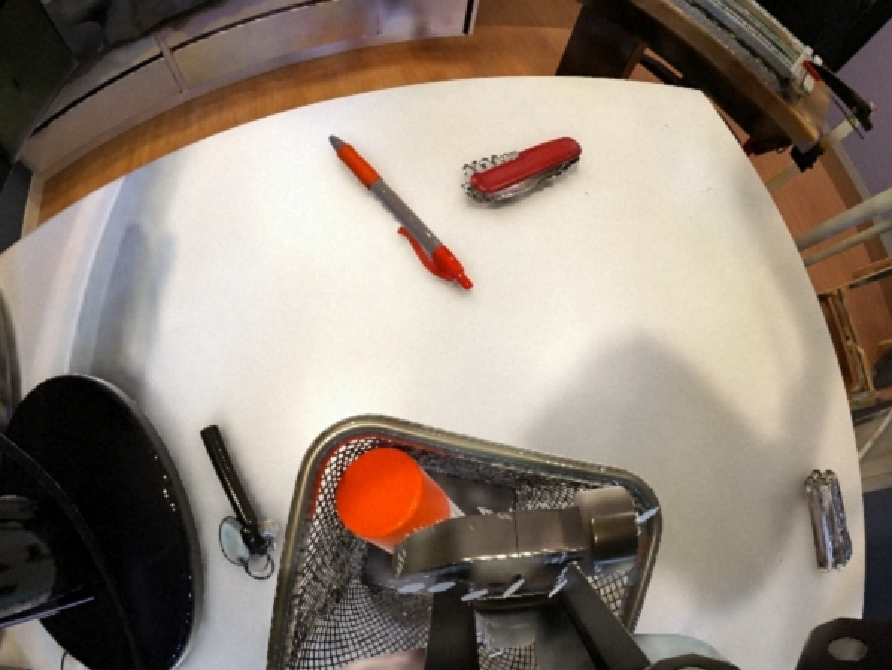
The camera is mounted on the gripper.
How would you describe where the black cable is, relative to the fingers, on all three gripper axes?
Looks like 8.7 inches to the left, 0.3 inches up and 1.5 inches forward.
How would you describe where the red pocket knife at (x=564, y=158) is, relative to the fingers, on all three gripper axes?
Looks like 2.4 inches to the right, 7.8 inches up and 5.6 inches forward.
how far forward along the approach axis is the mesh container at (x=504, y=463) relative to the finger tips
Approximately 0.9 inches.
